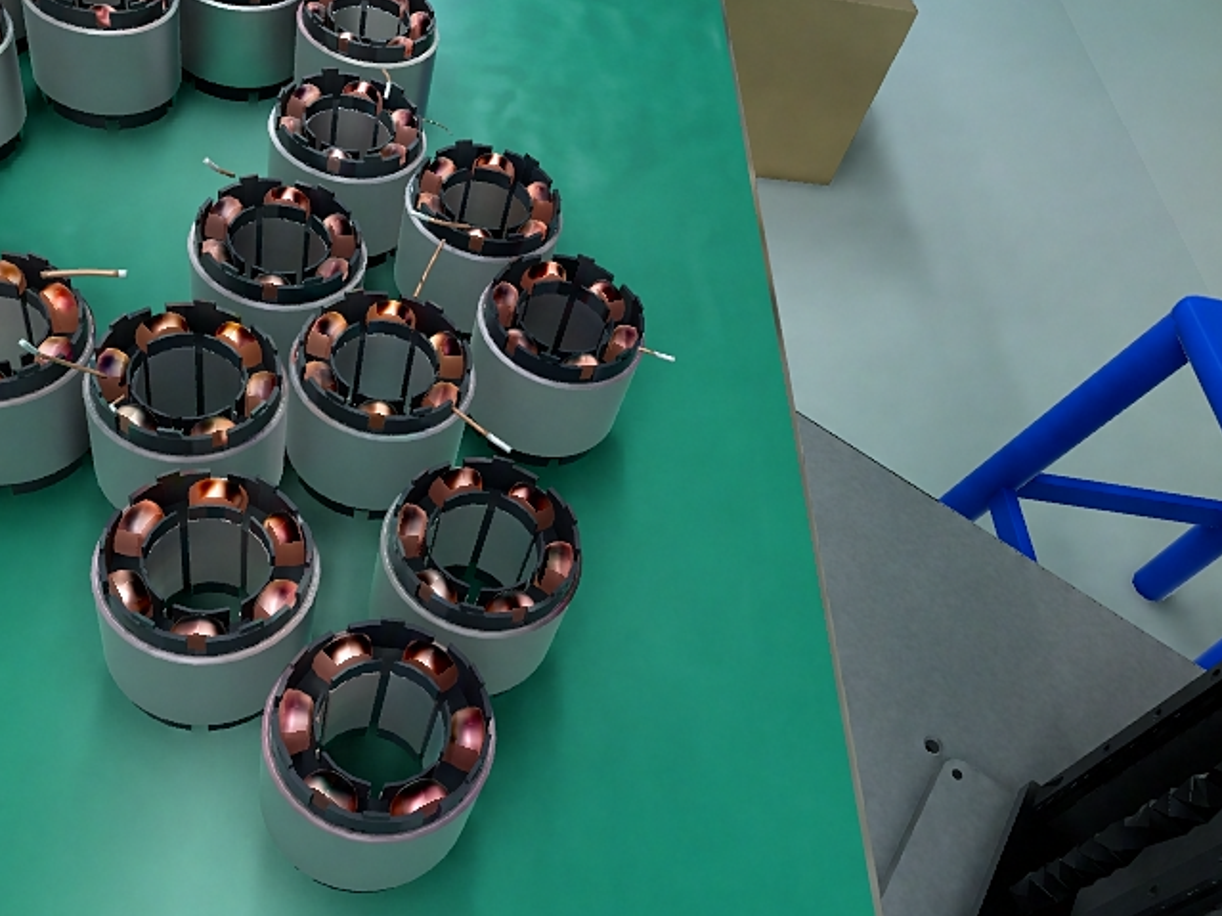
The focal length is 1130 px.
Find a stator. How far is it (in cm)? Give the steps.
Position in the image: (433, 542)
Opposite edges: (390, 506), (562, 617)
Span in the image = √((562 − 390)² + (617 − 506)²) = 205 px
True span ≈ 4.4 cm
Distance from the camera = focal length × true span / span in the image = 1130 × 4.4 / 205 = 24.3 cm
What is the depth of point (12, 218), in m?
0.323
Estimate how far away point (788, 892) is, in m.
0.251
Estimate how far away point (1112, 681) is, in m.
0.741
